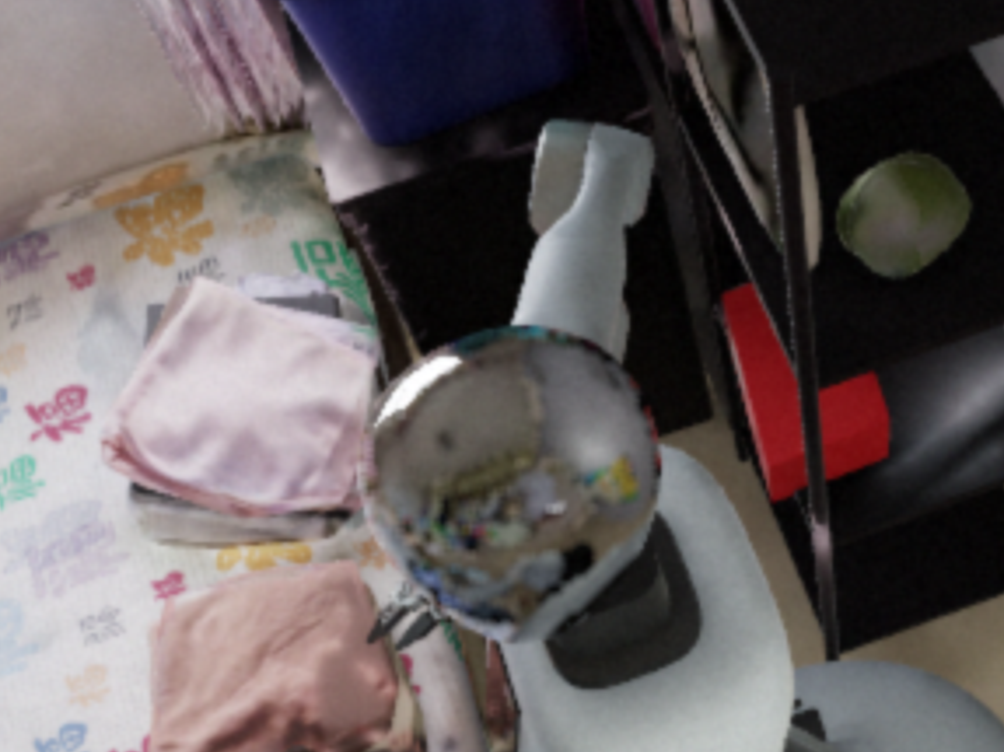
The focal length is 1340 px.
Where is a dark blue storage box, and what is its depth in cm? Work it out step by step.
Position in the image: (414, 19)
Edges: (293, 24), (584, 24)
Span in pixels = 584 - 293 = 291 px
Physical span ~ 34.6 cm
Distance from the camera = focal length * physical span / span in pixels = 1340 * 34.6 / 291 = 159.3 cm
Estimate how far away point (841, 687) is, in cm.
181.5
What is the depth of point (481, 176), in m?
1.718
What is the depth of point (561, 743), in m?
0.897
